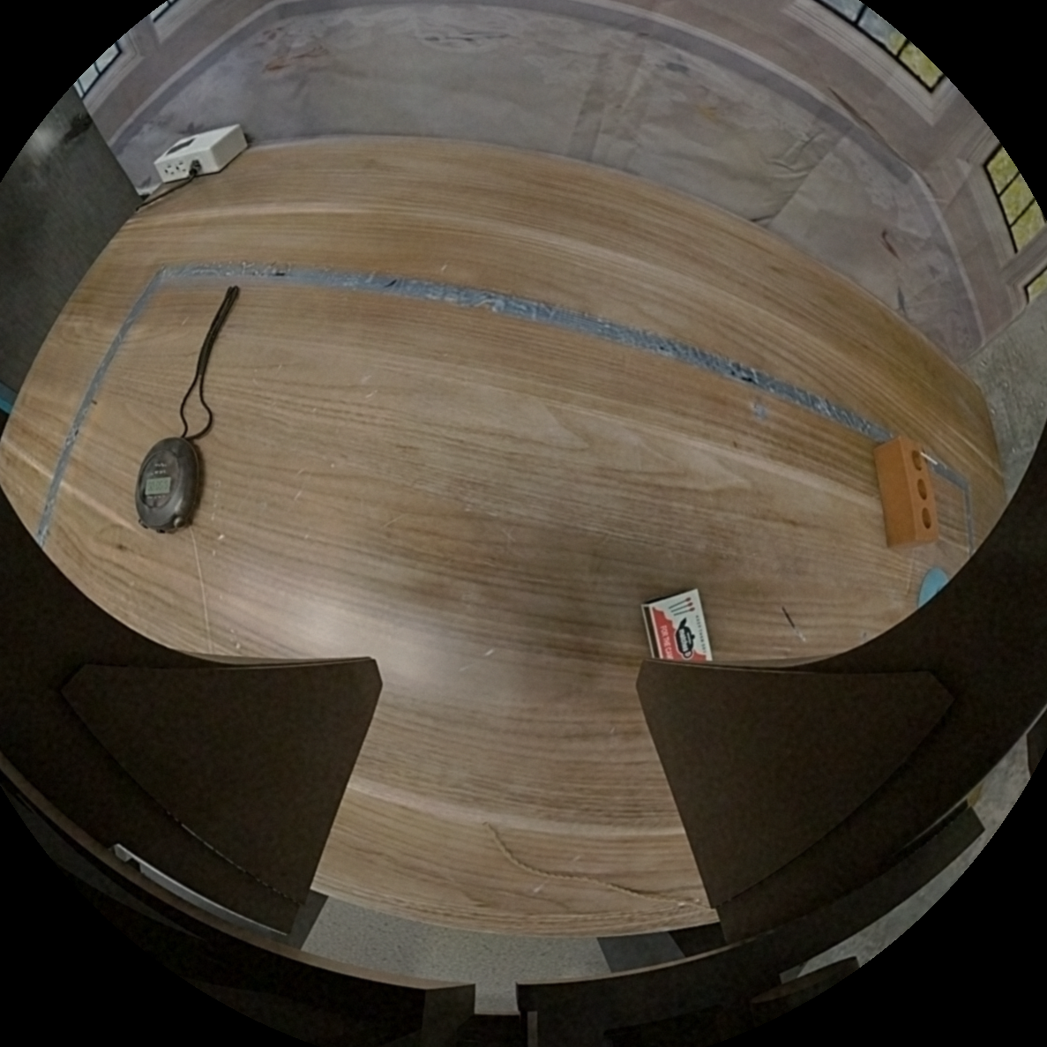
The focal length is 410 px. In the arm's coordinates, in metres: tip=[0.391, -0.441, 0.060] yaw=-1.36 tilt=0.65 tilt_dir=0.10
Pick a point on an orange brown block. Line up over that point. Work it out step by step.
Orange brown block: pixel (910, 517)
Spot straight below the gripper: (492, 635)
Gap right in the image ≈ 0.368 m
Gap up in the image ≈ 0.063 m
Image right, in the arm's axes = (cos(yaw), sin(yaw)) = (cos(-1.36), sin(-1.36)) = (0.209, -0.978)
Image up, in the arm's axes = (-sin(yaw), cos(yaw)) = (0.978, 0.209)
Move = gap right × image right + gap up × image up = 0.368 × (0.209, -0.978) + 0.063 × (0.978, 0.209) = (0.139, -0.347) m
Goal = tip + move = (0.391, -0.441) + (0.139, -0.347) = (0.530, -0.788) m
Distance to move = √(0.139² + (-0.347)²) = 0.374 m
Already lined up (within 0.02 m)? 0.374 ≥ 0.02, so no
